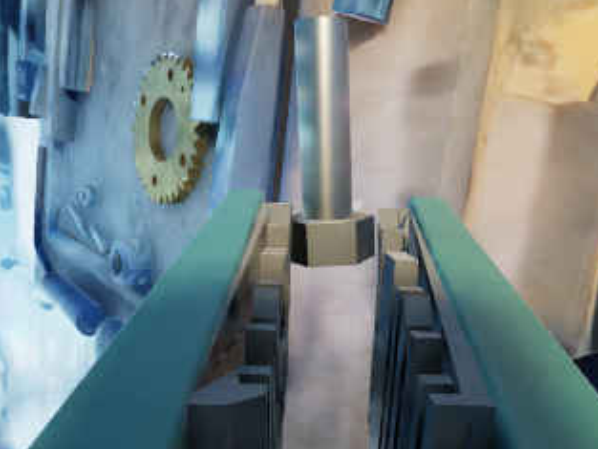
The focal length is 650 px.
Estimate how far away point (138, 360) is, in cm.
3.9
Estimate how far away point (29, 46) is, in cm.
47.7
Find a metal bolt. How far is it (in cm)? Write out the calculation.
Location: (325, 102)
Opposite edges: (332, 17), (332, 265)
Span in the image = 265 - 17 = 248 px
Physical span ≈ 2.7 cm
Distance = focal length × physical span / span in the image = 650 × 2.7 / 248 = 7.1 cm
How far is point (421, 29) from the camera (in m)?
0.217
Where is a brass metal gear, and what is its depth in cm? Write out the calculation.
Location: (161, 188)
Opposite edges: (171, 51), (171, 203)
Span in the image = 203 - 51 = 152 px
Physical span ≈ 7.8 cm
Distance = focal length × physical span / span in the image = 650 × 7.8 / 152 = 33.4 cm
